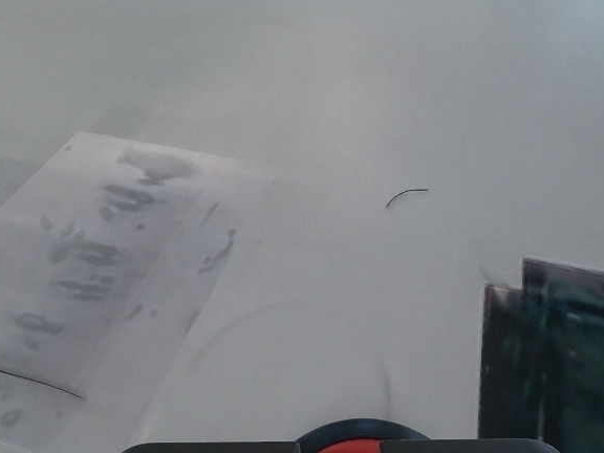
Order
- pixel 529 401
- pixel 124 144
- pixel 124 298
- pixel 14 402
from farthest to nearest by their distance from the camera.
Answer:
pixel 124 144, pixel 124 298, pixel 14 402, pixel 529 401

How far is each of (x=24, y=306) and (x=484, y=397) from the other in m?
0.271

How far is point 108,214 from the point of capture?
0.332m

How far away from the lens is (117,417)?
0.237m

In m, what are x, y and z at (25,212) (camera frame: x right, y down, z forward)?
(-0.195, -0.010, 0.338)

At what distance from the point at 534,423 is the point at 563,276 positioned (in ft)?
0.327

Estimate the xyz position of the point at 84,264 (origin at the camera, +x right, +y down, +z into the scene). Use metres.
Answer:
(-0.139, 0.025, 0.304)

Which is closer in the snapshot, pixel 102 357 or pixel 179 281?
pixel 102 357

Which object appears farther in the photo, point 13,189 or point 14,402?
point 13,189

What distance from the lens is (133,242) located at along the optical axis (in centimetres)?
31.3

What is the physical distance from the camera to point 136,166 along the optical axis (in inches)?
14.36

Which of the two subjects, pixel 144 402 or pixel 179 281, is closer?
pixel 144 402

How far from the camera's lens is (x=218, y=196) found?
33.7cm

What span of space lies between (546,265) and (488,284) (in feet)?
0.144

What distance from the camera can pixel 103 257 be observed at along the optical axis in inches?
12.08

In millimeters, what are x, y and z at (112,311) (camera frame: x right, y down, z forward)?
(-112, 51, 279)

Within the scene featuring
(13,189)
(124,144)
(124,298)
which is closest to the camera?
(124,298)

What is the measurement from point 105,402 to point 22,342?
6.7cm

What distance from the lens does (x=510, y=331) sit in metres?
0.251

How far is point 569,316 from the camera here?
10.01 inches

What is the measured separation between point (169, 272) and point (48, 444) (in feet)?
0.353

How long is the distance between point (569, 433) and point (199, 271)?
22.7cm

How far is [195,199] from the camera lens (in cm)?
33.7
